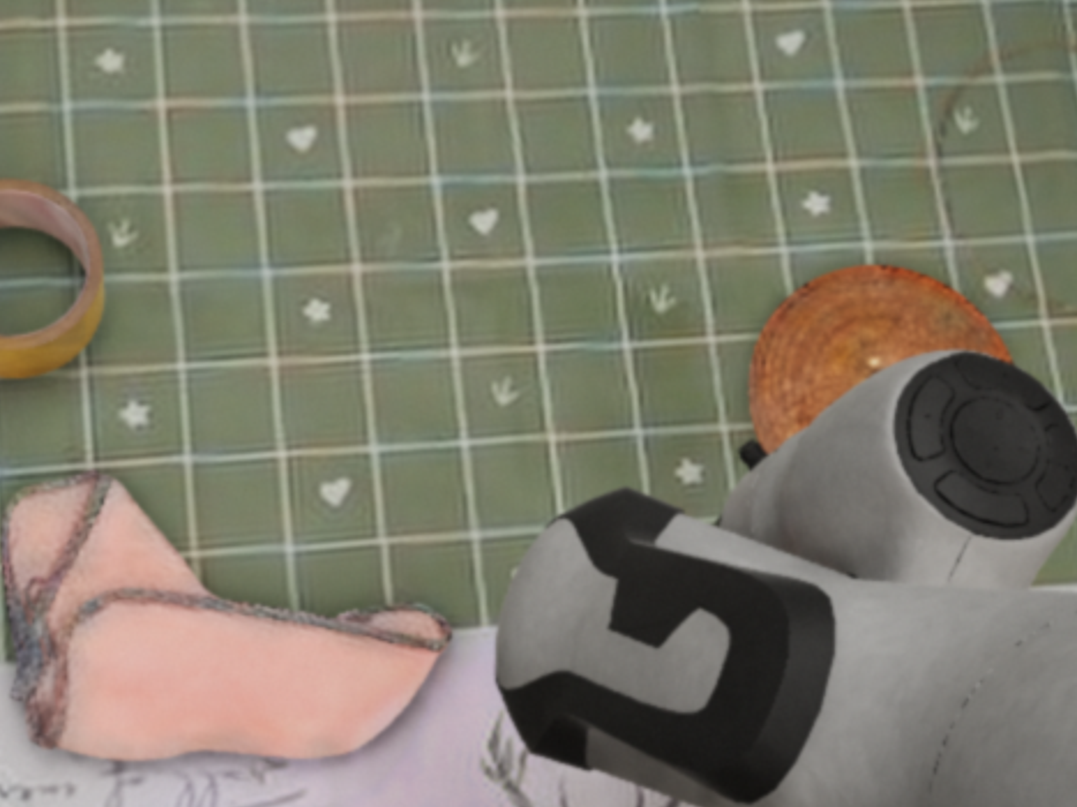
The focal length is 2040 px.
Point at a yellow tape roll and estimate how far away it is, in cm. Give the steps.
Position in the image: (38, 208)
Edge pixels: (9, 179), (9, 377)
Span in pixels = 377 - 179 = 198 px
Real span ≈ 10.0 cm
Depth = focal length · real span / span in pixels = 2040 · 10.0 / 198 = 103.0 cm
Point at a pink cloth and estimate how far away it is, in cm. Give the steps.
Position in the image: (208, 674)
Edge pixels: (5, 582), (374, 735)
Span in pixels = √((374 - 5)² + (735 - 582)²) = 399 px
Real span ≈ 19.8 cm
Depth = focal length · real span / span in pixels = 2040 · 19.8 / 399 = 101.2 cm
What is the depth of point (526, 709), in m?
0.70
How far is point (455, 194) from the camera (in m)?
1.11
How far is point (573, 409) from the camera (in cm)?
108.4
